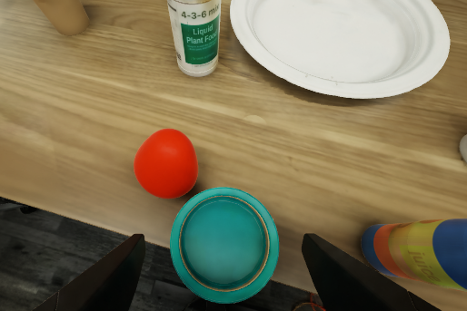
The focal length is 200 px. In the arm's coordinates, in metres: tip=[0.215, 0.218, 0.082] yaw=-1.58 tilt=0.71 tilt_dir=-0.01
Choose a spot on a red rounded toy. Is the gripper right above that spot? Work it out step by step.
Red rounded toy: at (172, 177)
Going straight down, the gripper lands at: (222, 242)
Offset right in the picture ≈ -0.029 m
Offset up in the picture ≈ 0.038 m
Picture right, in the arm's axes = (cos(yaw), sin(yaw)) = (cos(-1.58), sin(-1.58)) = (-0.009, -1.000)
Picture up, in the arm's axes = (-sin(yaw), cos(yaw)) = (1.000, -0.009)
Move = offset right × picture right + offset up × picture up = -0.029 × (-0.009, -1.000) + 0.038 × (1.000, -0.009) = (0.038, 0.029) m
Target = tip + move = (0.215, 0.218) + (0.038, 0.029) = (0.253, 0.247) m
Distance to move = √(0.038² + 0.029²) = 0.048 m
Lined up (within 0.02 m)? 0.048 ≥ 0.02, so no
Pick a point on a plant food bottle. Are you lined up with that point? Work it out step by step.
Plant food bottle: at (197, 48)
Going straight down, the gripper lands at: (222, 242)
Offset right in the picture ≈ -0.016 m
Offset up in the picture ≈ 0.154 m
Picture right, in the arm's axes = (cos(yaw), sin(yaw)) = (cos(-1.58), sin(-1.58)) = (-0.009, -1.000)
Picture up, in the arm's axes = (-sin(yaw), cos(yaw)) = (1.000, -0.009)
Move = offset right × picture right + offset up × picture up = -0.016 × (-0.009, -1.000) + 0.154 × (1.000, -0.009) = (0.154, 0.015) m
Target = tip + move = (0.215, 0.218) + (0.154, 0.015) = (0.369, 0.233) m
Distance to move = √(0.154² + 0.015²) = 0.155 m
Lined up (within 0.02 m)? 0.155 ≥ 0.02, so no
